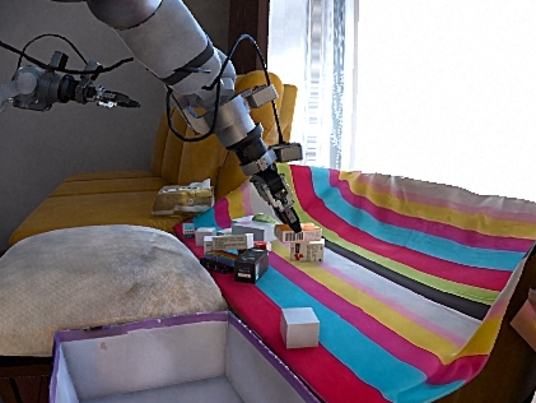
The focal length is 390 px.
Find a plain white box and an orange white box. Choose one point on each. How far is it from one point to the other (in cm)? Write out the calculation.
Plain white box: pixel (297, 322), depth ≈ 44.6 cm
Orange white box: pixel (280, 231), depth ≈ 64.9 cm
Offset in the image plane ≈ 10.5 cm
Depth offset = 64.9 − 44.6 = 20.3 cm
Straight-line distance = √(offset in the image plane² + depth offset²) = √(10.5² + 20.3²) = 22.9 cm
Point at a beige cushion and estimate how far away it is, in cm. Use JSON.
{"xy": [54, 267], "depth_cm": 49.6}
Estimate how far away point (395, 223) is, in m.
0.983
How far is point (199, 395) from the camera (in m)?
0.499
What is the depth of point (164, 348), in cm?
50.2
